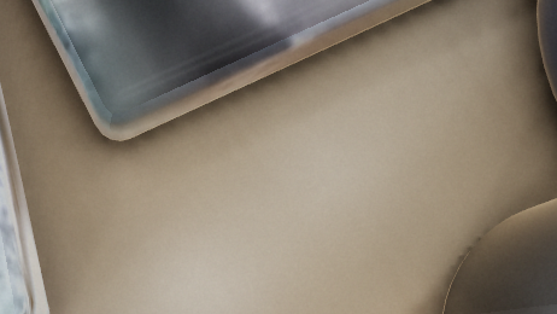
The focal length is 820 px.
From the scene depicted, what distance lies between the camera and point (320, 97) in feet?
0.887

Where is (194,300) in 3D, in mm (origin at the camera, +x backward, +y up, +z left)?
(-246, -44, 26)

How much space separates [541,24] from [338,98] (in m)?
0.067

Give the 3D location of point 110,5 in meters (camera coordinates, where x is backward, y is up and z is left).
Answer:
(-0.229, 0.042, 0.047)

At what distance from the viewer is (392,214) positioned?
0.870 feet

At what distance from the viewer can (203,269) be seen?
249 millimetres

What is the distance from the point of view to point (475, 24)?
0.942 feet

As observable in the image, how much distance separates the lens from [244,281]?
251 mm

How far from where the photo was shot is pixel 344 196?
0.264 metres

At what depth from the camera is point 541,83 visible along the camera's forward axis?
0.286 metres

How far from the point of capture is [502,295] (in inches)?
8.60

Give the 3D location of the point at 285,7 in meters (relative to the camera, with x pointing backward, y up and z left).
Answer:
(-0.238, 0.042, -0.001)

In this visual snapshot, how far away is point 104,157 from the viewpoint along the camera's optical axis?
0.252 metres
